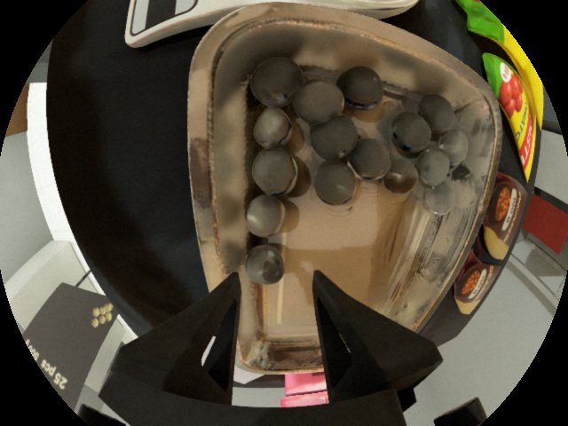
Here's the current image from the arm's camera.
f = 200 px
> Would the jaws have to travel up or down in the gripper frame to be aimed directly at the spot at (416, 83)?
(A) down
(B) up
B
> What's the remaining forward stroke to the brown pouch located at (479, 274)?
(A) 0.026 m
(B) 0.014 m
A
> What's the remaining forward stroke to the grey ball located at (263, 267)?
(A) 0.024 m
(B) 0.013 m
A
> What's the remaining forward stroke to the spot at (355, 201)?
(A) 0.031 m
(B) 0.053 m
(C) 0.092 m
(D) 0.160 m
B
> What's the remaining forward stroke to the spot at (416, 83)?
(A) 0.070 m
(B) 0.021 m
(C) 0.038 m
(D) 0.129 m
C
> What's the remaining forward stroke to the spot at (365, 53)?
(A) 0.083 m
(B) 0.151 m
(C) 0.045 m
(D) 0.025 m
D
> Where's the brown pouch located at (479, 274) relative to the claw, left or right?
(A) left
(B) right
B
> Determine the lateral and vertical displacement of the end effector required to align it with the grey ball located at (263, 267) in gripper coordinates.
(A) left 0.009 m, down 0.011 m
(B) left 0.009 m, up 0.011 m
A
